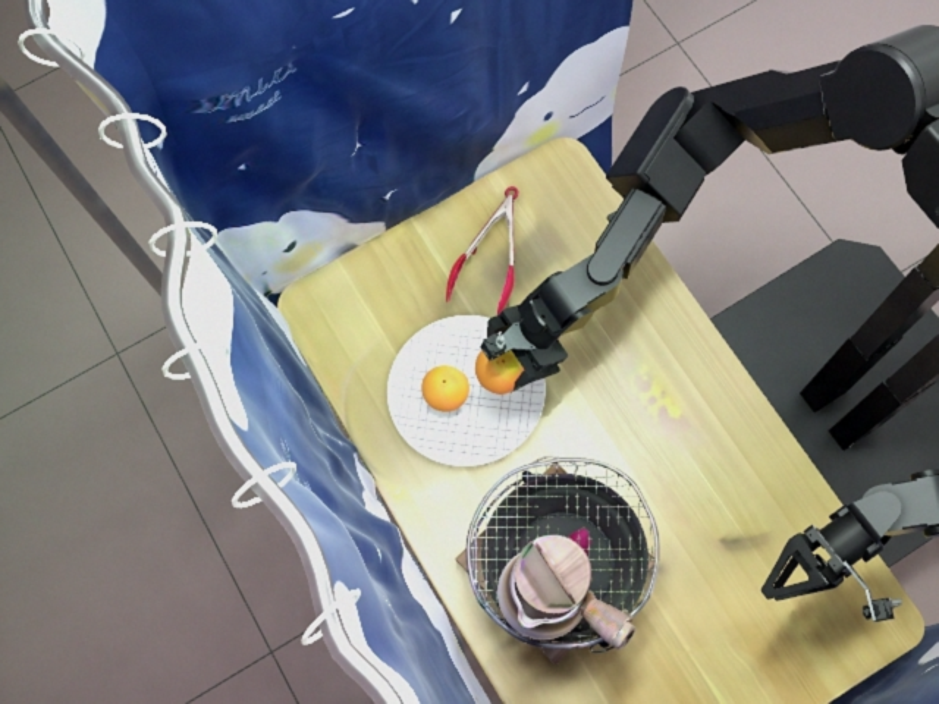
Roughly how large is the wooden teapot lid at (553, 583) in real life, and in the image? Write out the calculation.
Real size ≈ 9.8 cm
Opposite edges: (553, 535), (553, 614)
Size in pixels = 614 - 535 = 79 px
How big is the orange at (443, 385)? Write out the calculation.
Real size ≈ 7.5 cm
Opposite edges: (428, 371), (462, 404)
Size in pixels = √((462 - 428)² + (404 - 371)²) = 47 px
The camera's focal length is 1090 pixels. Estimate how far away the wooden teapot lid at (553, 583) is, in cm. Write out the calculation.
Depth = focal length × real size / size in pixels = 1090 × 9.8 / 79 = 135.2 cm
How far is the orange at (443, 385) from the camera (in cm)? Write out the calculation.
Depth = focal length × real size / size in pixels = 1090 × 7.5 / 47 = 173.9 cm
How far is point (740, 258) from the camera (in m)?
2.607
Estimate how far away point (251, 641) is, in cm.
237.7
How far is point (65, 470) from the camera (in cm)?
251.5
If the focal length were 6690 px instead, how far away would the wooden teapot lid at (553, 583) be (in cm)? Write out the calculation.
Depth = focal length × real size / size in pixels = 6690 × 9.8 / 79 = 829.9 cm
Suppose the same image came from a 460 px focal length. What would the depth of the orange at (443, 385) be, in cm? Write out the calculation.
Depth = focal length × real size / size in pixels = 460 × 7.5 / 47 = 73.4 cm
